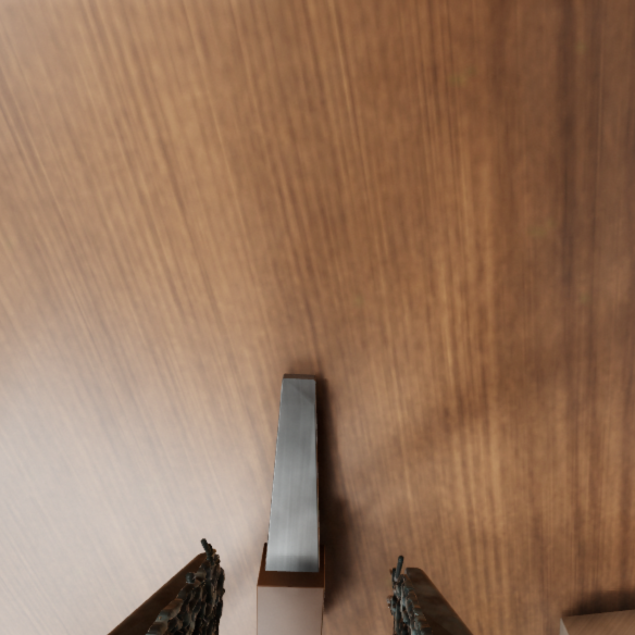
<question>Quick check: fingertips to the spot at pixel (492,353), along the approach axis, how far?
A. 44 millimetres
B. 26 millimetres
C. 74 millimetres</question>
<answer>B</answer>
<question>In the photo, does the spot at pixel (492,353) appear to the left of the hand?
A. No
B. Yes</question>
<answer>A</answer>
